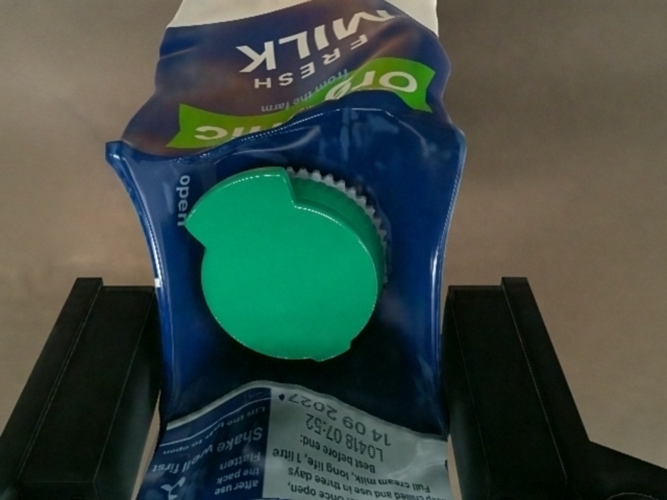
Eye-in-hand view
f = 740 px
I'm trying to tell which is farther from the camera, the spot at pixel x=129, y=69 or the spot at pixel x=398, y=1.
the spot at pixel x=129, y=69
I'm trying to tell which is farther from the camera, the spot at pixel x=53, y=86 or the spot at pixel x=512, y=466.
the spot at pixel x=53, y=86
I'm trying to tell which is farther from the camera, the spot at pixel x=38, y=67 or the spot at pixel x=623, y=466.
the spot at pixel x=38, y=67
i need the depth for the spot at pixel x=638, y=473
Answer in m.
roughly 0.101 m
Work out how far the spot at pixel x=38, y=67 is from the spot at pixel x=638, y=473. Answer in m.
roughly 0.313 m
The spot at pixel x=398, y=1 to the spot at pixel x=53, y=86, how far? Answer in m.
roughly 0.208 m
